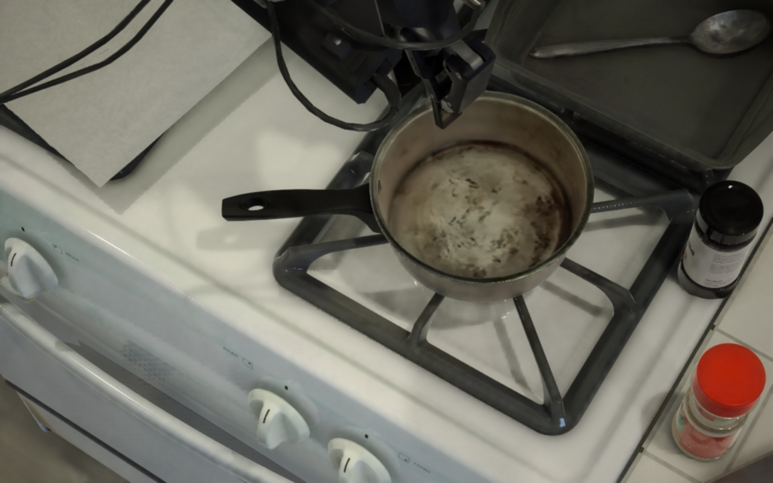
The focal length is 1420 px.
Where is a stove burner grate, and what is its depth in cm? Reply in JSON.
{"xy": [295, 268], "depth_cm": 108.6}
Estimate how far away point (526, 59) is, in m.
1.142
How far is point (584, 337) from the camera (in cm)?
108.6
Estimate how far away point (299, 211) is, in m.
1.028
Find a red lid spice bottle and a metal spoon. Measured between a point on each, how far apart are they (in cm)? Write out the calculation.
Red lid spice bottle: pixel (713, 438), depth ≈ 96.0 cm
Metal spoon: pixel (735, 32), depth ≈ 113.9 cm
Offset across the image ≈ 30.6 cm
Depth offset = 113.9 - 96.0 = 17.9 cm
Distance = √(offset across the image² + depth offset²) = √(30.6² + 17.9²) = 35.5 cm
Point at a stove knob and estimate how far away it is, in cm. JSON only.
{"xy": [290, 428], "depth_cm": 110.4}
